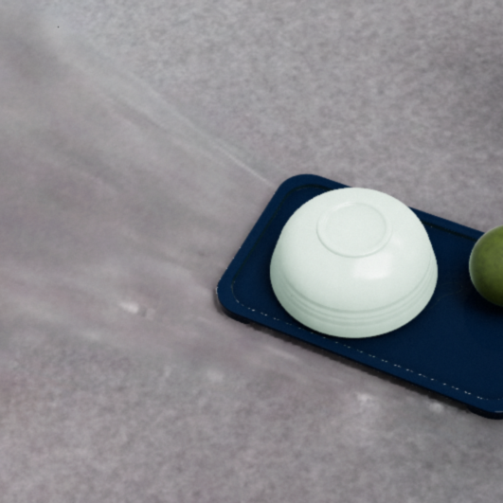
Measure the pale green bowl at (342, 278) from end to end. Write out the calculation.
Real size ≈ 13.1 cm
Edges: (280, 234), (431, 294)
Size in the image = √((431 − 280)² + (294 − 234)²) = 162 px
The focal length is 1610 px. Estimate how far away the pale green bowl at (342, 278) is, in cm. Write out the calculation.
Depth = focal length × real size / size in the image = 1610 × 13.1 / 162 = 130.2 cm
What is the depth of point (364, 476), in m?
1.221
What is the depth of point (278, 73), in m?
1.467
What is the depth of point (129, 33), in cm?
150.4
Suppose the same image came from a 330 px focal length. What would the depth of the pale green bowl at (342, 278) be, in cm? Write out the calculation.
Depth = focal length × real size / size in the image = 330 × 13.1 / 162 = 26.7 cm
